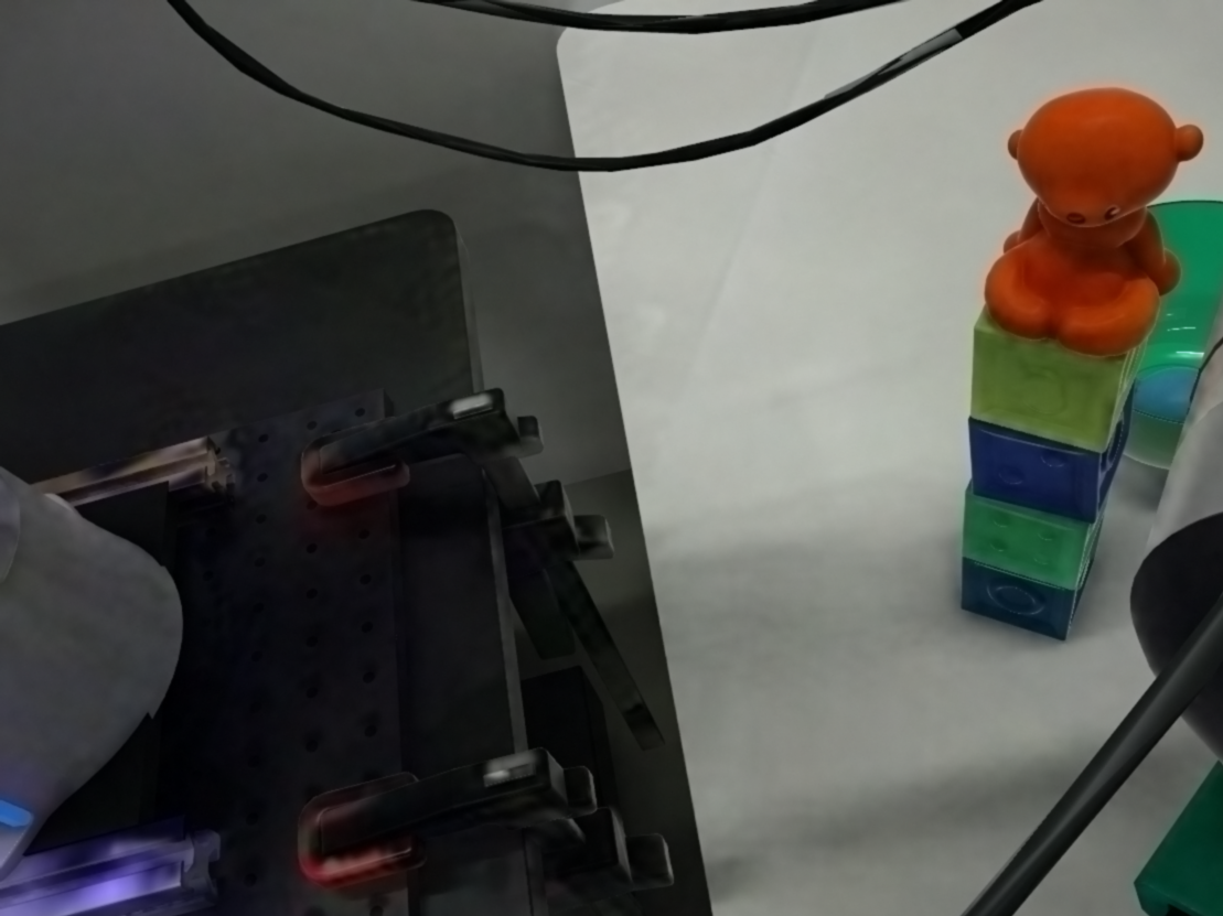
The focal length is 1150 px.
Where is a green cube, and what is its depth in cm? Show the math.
Pixel: (1059, 556)
Edges: (962, 528), (1095, 537)
Apparent size = sqrt((1095 - 962)^2 + (537 - 528)^2) = 133 px
True size: about 6.4 cm
Depth = focal length * true size / apparent size = 1150 * 6.4 / 133 = 55.3 cm
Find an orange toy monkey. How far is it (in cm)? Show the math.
Pixel: (1068, 255)
Edges: (1071, 350), (1114, 87)
Apparent size = sqrt((1114 - 1071)^2 + (350 - 87)^2) = 266 px
True size: about 8.6 cm
Depth = focal length * true size / apparent size = 1150 * 8.6 / 266 = 37.2 cm
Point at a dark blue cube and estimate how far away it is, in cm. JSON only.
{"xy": [999, 593], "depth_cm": 57.0}
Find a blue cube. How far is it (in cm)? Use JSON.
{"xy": [1007, 474], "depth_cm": 48.6}
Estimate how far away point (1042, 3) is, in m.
0.859
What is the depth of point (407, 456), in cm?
53.1
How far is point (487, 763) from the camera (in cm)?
42.4
